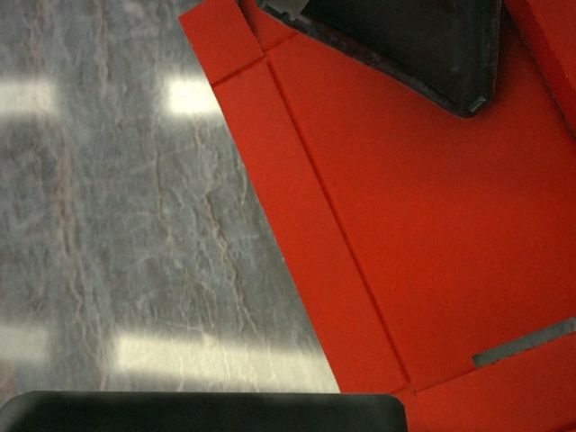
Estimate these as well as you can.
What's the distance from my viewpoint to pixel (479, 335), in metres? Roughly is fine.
0.19 metres
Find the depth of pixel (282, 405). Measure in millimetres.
32 millimetres
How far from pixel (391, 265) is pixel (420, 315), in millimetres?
18 millimetres
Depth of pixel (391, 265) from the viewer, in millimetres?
199 millimetres
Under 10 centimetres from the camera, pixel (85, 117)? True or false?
false
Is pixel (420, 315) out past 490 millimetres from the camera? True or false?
false
